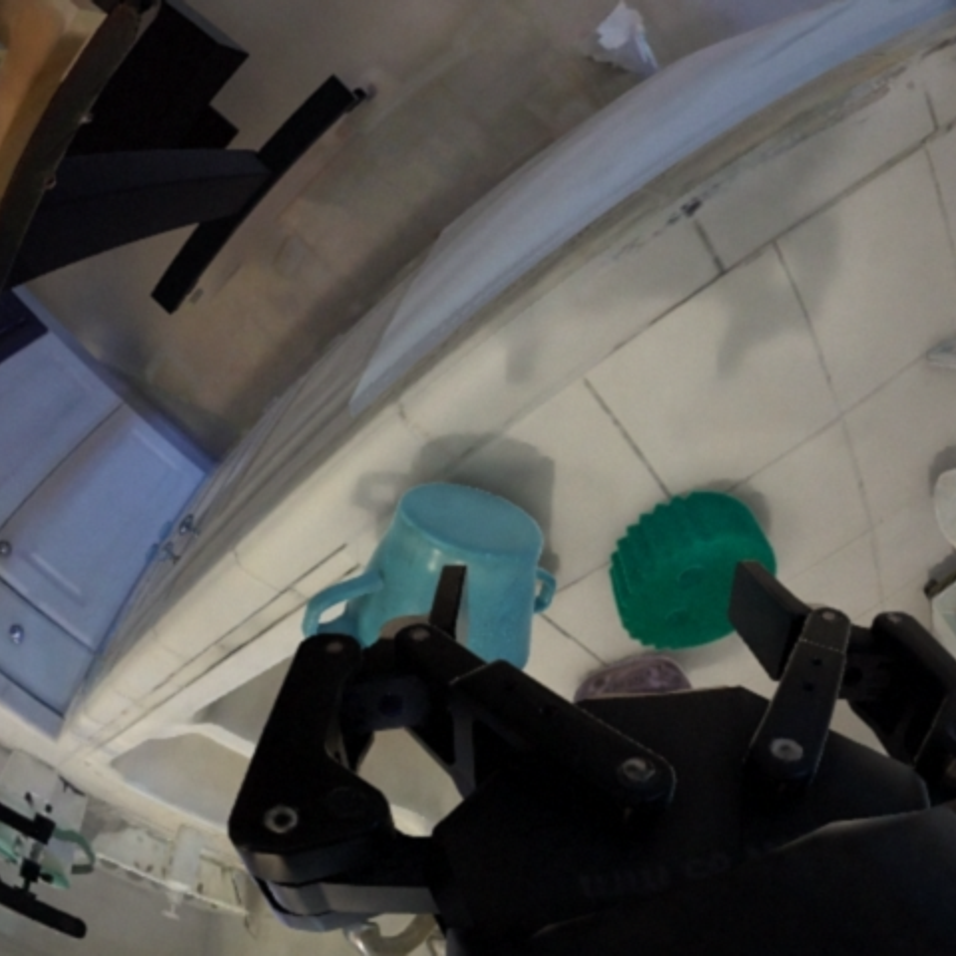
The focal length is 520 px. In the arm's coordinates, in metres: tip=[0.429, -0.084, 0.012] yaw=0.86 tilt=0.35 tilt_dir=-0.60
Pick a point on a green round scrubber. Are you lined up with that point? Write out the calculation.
Green round scrubber: pixel (674, 554)
Where the gripper would land: (562, 424)
Gap right in the picture: about 0.056 m
Gap up in the picture: about -0.052 m
Picture right, in the arm's axes = (cos(yaw), sin(yaw)) = (cos(0.86), sin(0.86)) = (0.652, 0.758)
Picture up, in the arm's axes = (-sin(yaw), cos(yaw)) = (-0.758, 0.652)
Move = gap right * picture right + gap up * picture up = 0.056 * (0.652, 0.758) + (-0.052) * (-0.758, 0.652) = (0.076, 0.009) m
New position = tip + move = (0.429, -0.084) + (0.076, 0.009) = (0.505, -0.075) m
Length of the move = sqrt(0.076^2 + 0.009^2) = 0.077 m
Lined up (within 0.02 m)? 0.077 >= 0.02, so no
